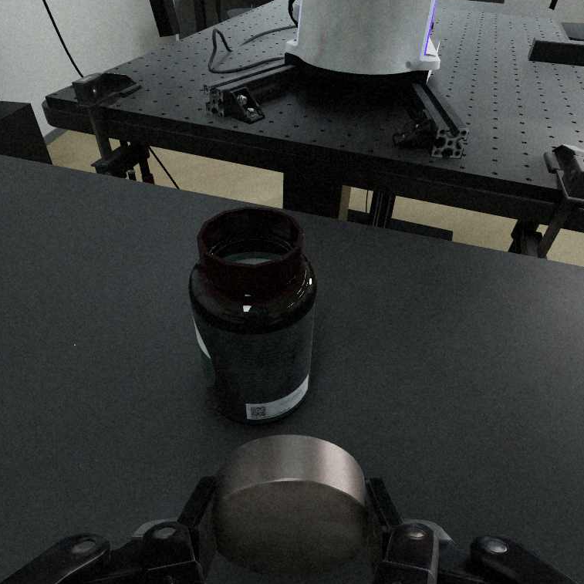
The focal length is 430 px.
Operator: For this image, determine the depth of point x=335, y=281. Answer in centimeters.
Robot: 34.9 cm
Operator: I need to know which is nearer the camera, point x=167, y=220 or the bottle located at x=254, y=299.
Robot: The bottle located at x=254, y=299
Operator: Work out how far point x=50, y=108 is from the camera's viewpoint. Answer in centimeters.
Robot: 52.8 cm
Operator: Can you tell if point x=430, y=6 is more than 20 cm away from the camera? (yes/no)
Robot: Yes
